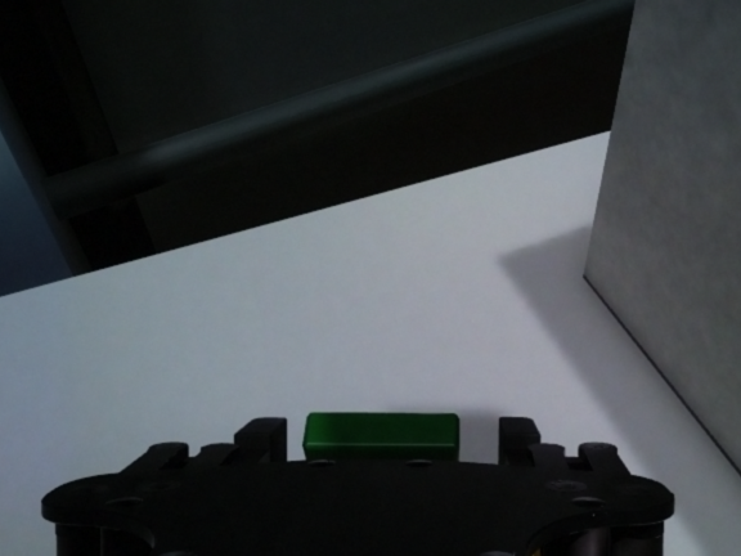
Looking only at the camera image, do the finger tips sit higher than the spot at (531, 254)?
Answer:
no
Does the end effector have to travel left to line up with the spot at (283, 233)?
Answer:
yes
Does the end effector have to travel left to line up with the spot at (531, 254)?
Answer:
no
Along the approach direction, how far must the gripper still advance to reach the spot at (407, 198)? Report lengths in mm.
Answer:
170
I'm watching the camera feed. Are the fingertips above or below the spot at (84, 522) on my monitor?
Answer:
above
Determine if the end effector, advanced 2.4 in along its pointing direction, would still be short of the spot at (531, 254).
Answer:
yes
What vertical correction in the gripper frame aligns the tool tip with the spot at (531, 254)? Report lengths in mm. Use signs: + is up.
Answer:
49
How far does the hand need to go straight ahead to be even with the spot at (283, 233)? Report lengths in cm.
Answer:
15.4
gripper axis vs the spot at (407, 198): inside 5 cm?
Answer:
no
